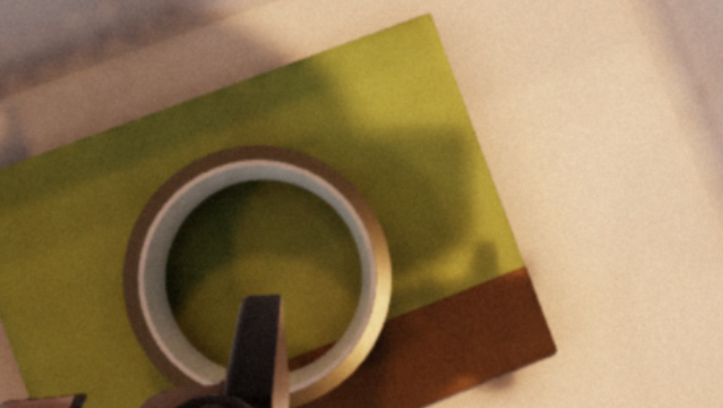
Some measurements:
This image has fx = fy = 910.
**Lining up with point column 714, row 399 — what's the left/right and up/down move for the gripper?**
Roughly 13.0 cm right and 13.5 cm down.

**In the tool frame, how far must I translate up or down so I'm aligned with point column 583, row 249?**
Shift 7.3 cm down.

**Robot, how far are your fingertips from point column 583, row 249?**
About 23.8 cm.

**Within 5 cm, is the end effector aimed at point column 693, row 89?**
no

